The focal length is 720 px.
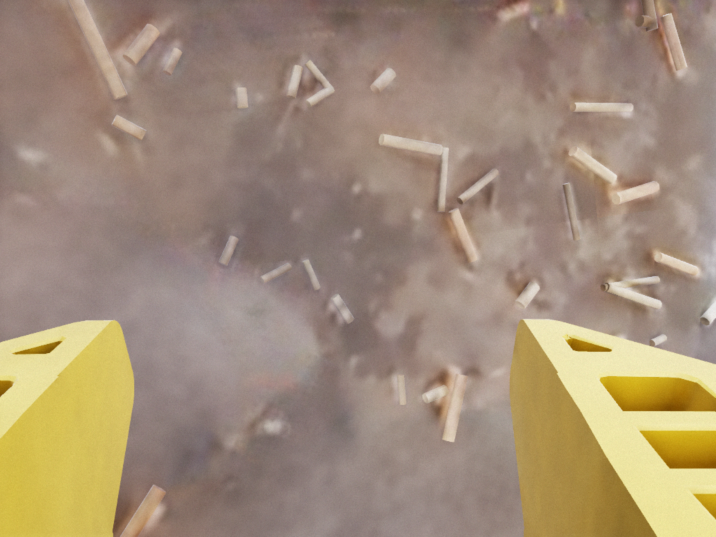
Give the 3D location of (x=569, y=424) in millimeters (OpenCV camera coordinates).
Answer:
(22, 16, 74)

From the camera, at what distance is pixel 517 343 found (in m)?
0.102

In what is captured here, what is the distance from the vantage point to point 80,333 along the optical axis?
92mm

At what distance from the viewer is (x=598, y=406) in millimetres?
71

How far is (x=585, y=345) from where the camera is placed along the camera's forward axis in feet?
0.296

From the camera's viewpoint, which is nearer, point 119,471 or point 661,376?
point 661,376

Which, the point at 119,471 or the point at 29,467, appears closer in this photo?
the point at 29,467

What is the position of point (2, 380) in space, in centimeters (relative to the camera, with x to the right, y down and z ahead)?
(-3.9, 1.2, 7.9)

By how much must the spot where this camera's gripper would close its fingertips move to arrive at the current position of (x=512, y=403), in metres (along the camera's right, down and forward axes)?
(0.028, 0.009, 0.002)

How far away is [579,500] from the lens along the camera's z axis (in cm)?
7.0

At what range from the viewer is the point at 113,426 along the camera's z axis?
3.84 inches

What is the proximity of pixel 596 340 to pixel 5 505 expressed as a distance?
0.068 m

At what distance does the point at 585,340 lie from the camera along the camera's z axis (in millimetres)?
90

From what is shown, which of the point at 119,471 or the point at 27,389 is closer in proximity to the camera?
the point at 27,389

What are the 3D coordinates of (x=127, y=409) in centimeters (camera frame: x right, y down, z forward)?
(-3.3, 2.0, 10.4)

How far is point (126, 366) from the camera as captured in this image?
0.340 feet

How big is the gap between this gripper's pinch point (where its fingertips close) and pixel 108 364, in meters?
0.029

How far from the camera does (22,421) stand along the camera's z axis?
0.070m

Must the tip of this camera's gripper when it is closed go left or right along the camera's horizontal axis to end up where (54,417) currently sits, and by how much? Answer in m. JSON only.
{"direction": "left", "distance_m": 0.027}

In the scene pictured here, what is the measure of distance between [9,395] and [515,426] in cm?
6.6

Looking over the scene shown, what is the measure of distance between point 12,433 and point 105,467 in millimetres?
28

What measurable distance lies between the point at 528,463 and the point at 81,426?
0.057 m

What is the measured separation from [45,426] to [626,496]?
0.057 m
